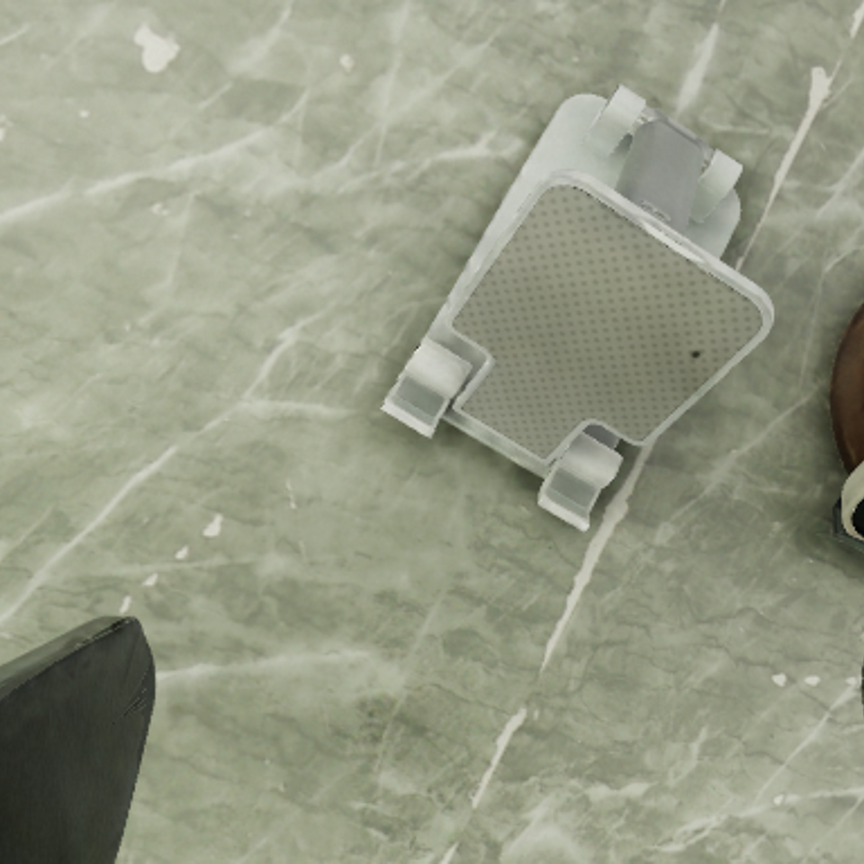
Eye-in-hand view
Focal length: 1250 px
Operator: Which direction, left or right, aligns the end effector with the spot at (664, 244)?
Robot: right
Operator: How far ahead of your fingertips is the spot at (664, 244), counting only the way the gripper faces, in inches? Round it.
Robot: 6 in
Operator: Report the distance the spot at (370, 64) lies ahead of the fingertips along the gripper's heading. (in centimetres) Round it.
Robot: 25 cm
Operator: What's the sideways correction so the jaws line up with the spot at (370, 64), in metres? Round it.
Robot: 0.05 m to the left
